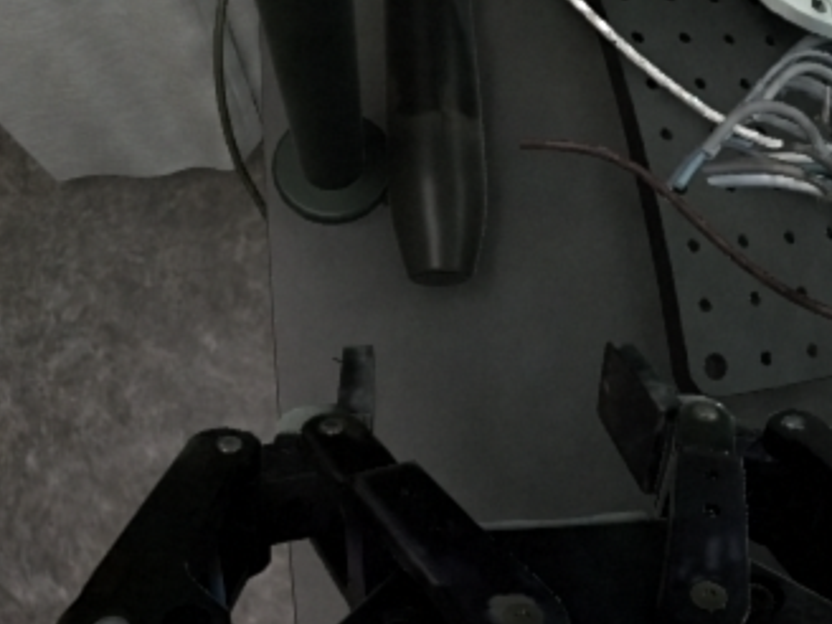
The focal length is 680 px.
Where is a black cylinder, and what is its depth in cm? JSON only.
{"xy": [445, 82], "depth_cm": 25.1}
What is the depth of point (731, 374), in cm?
24.3
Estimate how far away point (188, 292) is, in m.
1.277
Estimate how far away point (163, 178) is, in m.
1.329
